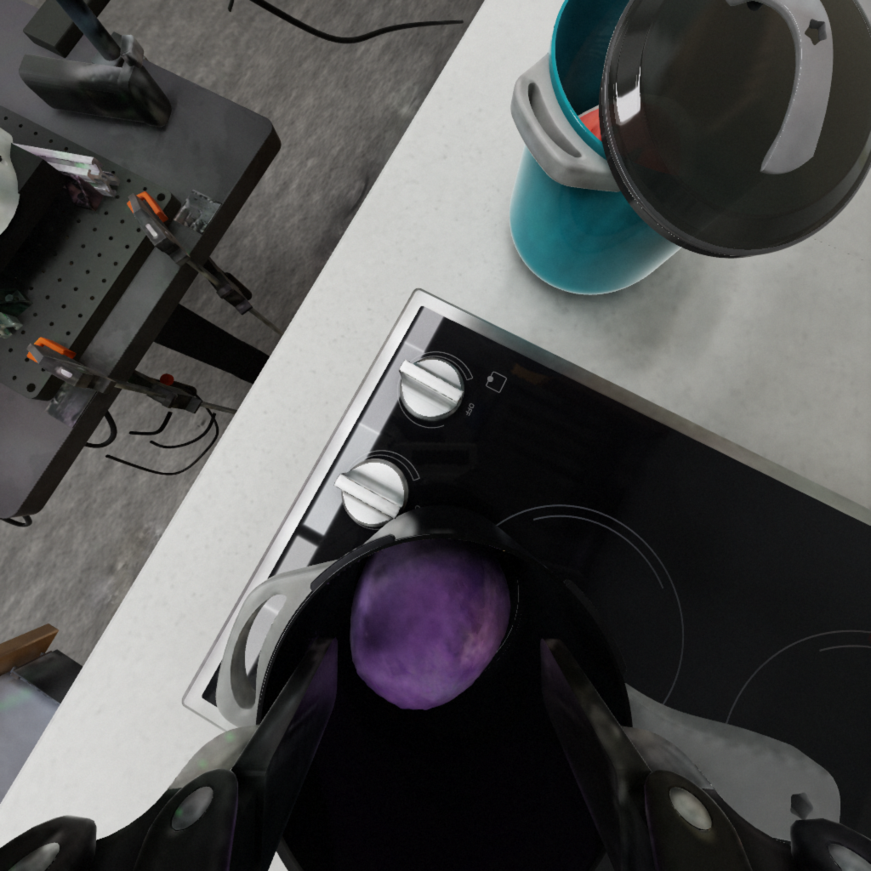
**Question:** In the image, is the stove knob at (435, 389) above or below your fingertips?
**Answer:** Above.

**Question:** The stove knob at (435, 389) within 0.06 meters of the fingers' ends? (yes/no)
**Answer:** No.

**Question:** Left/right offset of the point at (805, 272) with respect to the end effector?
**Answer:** Right 0.26 meters.

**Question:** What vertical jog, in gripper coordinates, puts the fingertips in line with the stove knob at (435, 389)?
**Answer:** Up 0.11 meters.

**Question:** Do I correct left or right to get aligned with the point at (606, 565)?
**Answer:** Right.

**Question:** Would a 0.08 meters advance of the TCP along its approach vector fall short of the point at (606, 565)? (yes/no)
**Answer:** No.

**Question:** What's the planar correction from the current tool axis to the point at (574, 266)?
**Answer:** Right 0.08 meters, then up 0.18 meters.

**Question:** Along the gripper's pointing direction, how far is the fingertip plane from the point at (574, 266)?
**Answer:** 0.04 meters.

